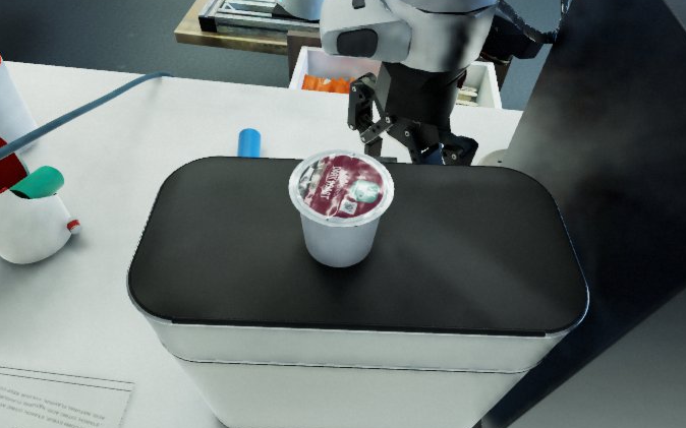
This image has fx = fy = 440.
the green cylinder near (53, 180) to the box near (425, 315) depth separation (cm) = 25
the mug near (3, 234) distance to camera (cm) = 43
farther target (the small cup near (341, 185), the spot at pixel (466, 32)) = spot at pixel (466, 32)
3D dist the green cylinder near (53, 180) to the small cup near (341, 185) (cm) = 40
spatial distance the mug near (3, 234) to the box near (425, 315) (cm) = 43
